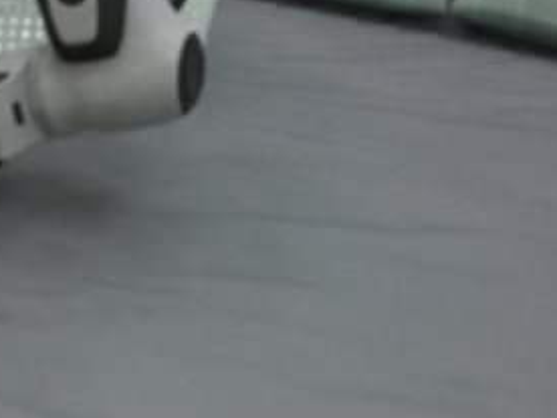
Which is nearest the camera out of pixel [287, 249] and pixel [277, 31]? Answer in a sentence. For pixel [287, 249] versus pixel [277, 31], closer to the camera is pixel [287, 249].
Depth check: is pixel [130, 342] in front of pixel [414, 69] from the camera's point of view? Yes.
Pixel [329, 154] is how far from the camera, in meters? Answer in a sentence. Pixel [329, 154] lies at roughly 1.38 metres from the camera.
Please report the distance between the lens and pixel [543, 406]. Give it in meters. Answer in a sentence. Along the camera's viewing axis, pixel [543, 406] is 1.01 metres out.
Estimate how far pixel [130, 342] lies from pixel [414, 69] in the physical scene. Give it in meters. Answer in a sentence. Pixel [414, 69] and pixel [130, 342] are 0.84 metres apart.
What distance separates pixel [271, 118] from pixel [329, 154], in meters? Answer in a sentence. The segment joining pixel [271, 118] and pixel [329, 154] has a length of 0.10 metres.
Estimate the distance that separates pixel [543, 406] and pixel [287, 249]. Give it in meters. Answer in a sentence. The Euclidean distance from pixel [543, 406] to pixel [287, 249] measures 0.28 metres.
